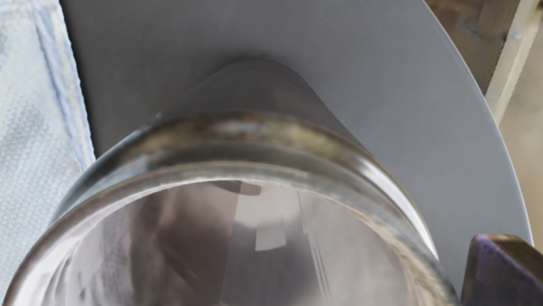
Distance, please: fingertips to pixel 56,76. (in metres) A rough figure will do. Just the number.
0.22

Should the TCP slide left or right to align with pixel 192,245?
left

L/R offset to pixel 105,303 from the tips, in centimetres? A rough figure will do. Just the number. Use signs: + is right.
-3

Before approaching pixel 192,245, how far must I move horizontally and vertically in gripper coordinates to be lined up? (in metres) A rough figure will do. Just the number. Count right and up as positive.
(-0.02, -0.04)

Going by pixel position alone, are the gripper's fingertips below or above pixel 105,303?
above

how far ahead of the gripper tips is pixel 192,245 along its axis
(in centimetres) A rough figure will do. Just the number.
7

